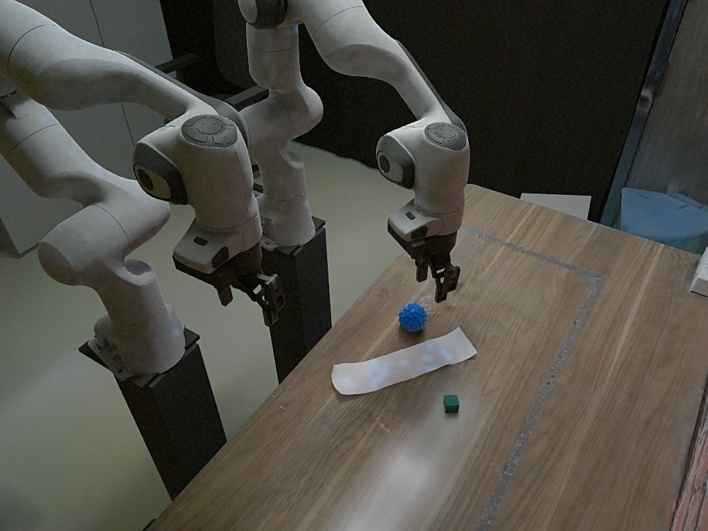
The distance of the white paper strip at x=434, y=355 from the blue spiky ball at x=413, y=317 is about 10 cm.
Comparing the white paper strip at x=434, y=355 and the surface at x=142, y=193, the smaller distance from the camera belongs to the surface at x=142, y=193.
The direct distance between the surface at x=142, y=193 and the surface at x=137, y=307 works out to 22 cm.
